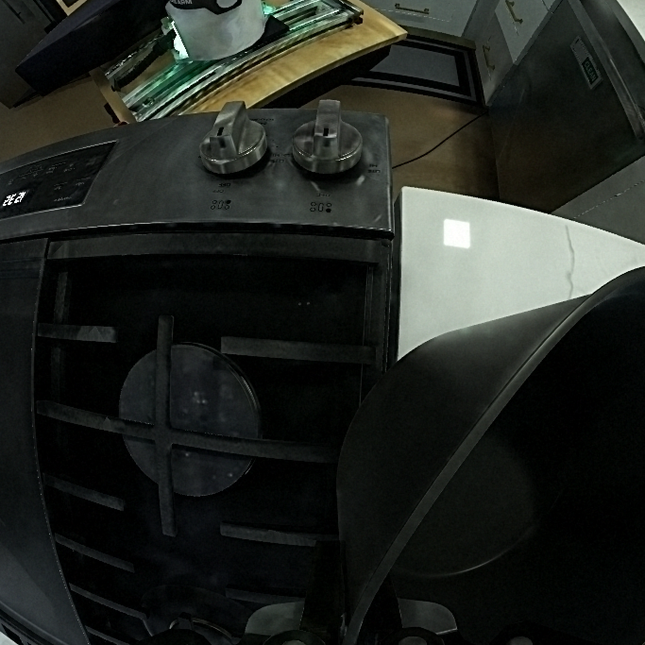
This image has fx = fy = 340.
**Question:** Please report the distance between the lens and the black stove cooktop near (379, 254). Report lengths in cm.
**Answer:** ~19.5 centimetres

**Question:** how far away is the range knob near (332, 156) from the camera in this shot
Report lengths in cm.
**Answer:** ~20.6 centimetres

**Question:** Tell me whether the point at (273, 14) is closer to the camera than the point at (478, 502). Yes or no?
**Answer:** no

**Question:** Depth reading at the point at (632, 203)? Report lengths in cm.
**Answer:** ~42.1 centimetres

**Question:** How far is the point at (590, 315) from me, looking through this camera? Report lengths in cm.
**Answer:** ~9.5 centimetres

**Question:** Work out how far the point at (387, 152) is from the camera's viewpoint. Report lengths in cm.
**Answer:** ~23.8 centimetres

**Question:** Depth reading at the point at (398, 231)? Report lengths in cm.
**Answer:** ~23.4 centimetres

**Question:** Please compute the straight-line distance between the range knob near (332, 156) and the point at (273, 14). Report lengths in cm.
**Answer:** ~53.2 centimetres

